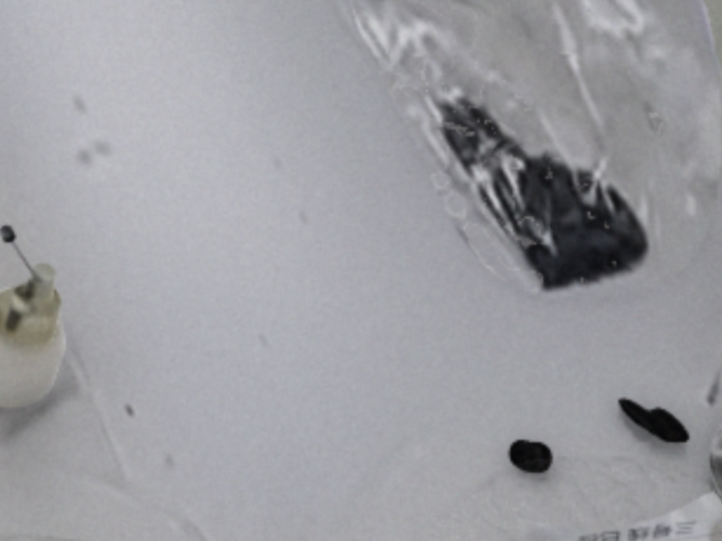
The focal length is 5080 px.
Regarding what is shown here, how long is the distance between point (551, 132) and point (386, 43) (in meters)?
0.089

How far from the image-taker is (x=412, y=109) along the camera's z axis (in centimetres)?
232.1

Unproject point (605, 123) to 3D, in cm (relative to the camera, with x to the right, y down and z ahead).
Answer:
(11.2, -6.8, 233.8)

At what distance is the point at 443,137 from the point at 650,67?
124 millimetres

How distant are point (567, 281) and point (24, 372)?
0.283 meters

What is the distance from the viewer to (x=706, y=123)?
2369mm

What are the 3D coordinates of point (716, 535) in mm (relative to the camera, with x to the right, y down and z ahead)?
(148, 111, 2128)

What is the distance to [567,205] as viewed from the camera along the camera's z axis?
2.299 meters

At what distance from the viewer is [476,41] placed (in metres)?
2.344

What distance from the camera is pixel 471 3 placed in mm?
2364

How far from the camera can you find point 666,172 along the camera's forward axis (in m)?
2.336

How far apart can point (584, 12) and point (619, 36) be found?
0.067ft

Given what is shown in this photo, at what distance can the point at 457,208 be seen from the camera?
90.04 inches

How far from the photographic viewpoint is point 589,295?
2274 mm

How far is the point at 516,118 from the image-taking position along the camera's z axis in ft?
7.628

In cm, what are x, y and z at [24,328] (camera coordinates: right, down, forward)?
(-13.9, 2.4, 209.5)

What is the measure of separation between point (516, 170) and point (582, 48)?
0.311 ft

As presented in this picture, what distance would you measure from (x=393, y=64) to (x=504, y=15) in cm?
6.5
